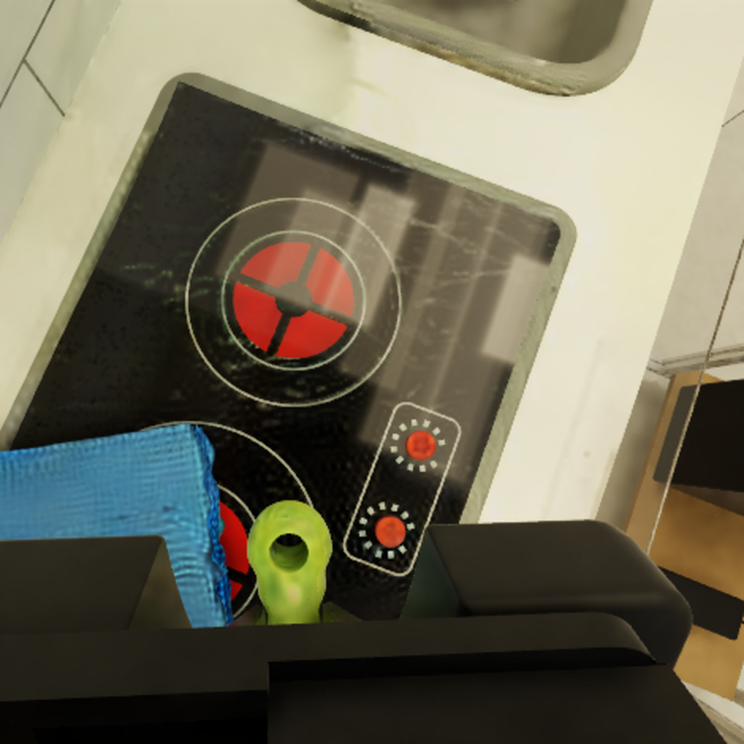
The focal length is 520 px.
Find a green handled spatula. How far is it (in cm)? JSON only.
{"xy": [285, 594], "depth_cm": 13.4}
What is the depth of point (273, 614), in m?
0.138
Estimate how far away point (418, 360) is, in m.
0.218
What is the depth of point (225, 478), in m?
0.211
